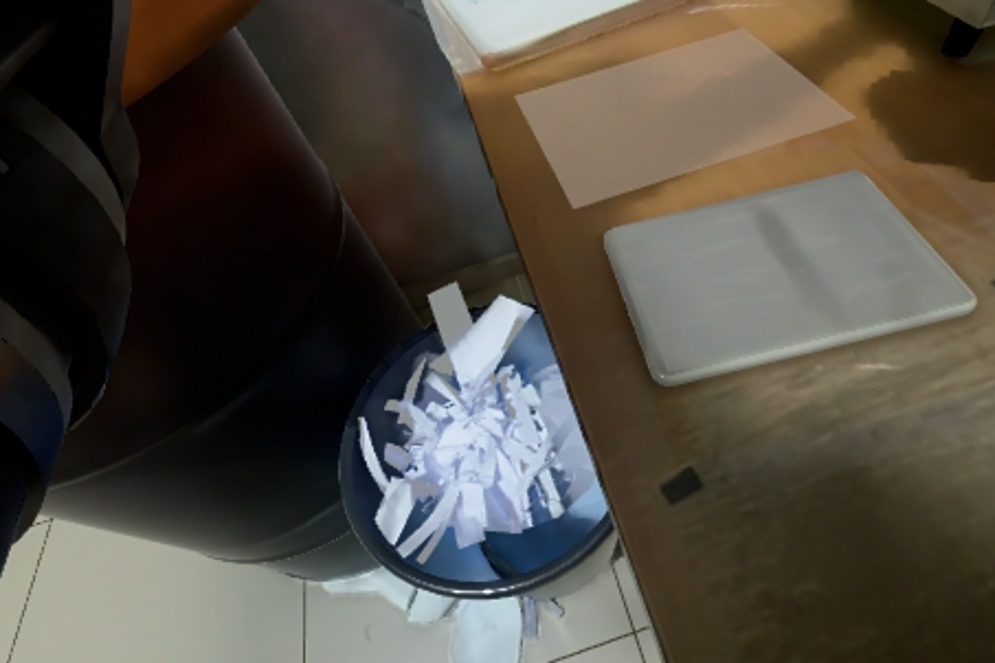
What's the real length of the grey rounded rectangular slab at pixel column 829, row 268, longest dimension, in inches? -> 5.8
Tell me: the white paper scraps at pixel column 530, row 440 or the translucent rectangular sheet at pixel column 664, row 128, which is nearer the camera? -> translucent rectangular sheet
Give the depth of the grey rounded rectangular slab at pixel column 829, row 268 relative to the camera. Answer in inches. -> 9.5
